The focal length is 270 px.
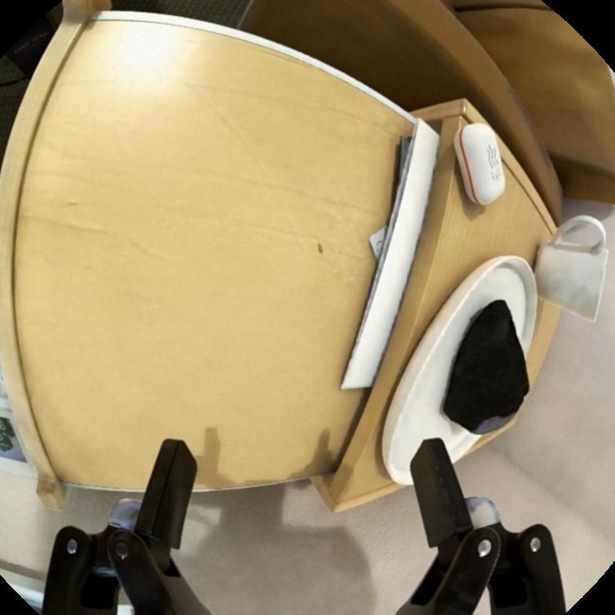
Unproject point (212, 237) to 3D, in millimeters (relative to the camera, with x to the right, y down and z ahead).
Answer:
(-52, -38, 140)

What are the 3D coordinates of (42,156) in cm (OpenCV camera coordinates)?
(-14.1, -8.3, 8.0)

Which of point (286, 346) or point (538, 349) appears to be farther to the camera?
point (538, 349)

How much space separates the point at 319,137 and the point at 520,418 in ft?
2.433

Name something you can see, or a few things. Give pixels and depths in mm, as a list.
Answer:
- white mug (564, 277): 216 mm
- white earbud case (485, 160): 139 mm

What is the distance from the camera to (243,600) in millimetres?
162

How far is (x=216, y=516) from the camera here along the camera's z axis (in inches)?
10.50

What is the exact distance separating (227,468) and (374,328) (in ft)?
0.539

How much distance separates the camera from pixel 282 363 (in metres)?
0.184

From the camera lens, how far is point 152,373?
0.476 ft

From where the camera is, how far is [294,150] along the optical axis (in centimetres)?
14.4

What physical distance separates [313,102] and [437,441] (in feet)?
0.617

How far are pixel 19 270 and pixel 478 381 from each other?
330 mm

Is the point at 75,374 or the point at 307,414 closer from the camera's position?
the point at 75,374

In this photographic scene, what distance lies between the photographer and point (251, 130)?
13.0 centimetres

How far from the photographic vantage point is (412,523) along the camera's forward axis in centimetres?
31.0

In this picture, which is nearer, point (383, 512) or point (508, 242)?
point (508, 242)

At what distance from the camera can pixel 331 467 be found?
250 millimetres
